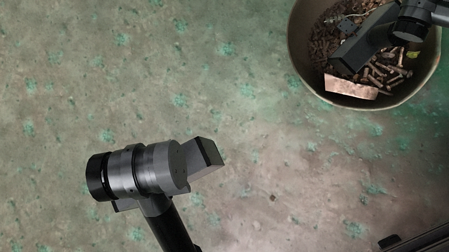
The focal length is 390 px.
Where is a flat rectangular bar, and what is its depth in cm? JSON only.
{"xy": [352, 90], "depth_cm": 90.8}
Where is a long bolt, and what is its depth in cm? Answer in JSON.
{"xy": [395, 69], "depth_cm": 89.6}
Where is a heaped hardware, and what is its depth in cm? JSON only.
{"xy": [313, 35], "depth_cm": 96.1}
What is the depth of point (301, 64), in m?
0.954
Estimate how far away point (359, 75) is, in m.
0.930
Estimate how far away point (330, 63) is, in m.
0.814
